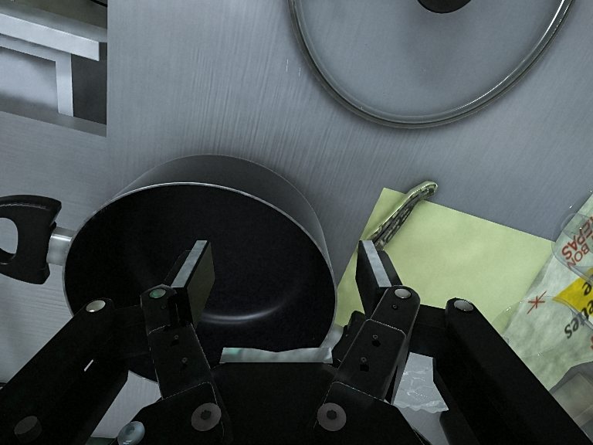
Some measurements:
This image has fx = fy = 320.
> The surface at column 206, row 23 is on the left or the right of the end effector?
Left.
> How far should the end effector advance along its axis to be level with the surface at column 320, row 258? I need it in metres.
0.178 metres.
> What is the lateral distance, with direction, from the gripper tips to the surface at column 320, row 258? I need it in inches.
Right: 1.3 inches.
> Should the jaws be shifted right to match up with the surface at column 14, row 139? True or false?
False.
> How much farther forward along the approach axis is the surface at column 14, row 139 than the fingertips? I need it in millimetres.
182 millimetres.
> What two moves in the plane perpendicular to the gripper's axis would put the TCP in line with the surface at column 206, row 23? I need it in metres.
Left: 0.072 metres; up: 0.117 metres.
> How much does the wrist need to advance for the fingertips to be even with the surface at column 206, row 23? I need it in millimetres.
184 millimetres.
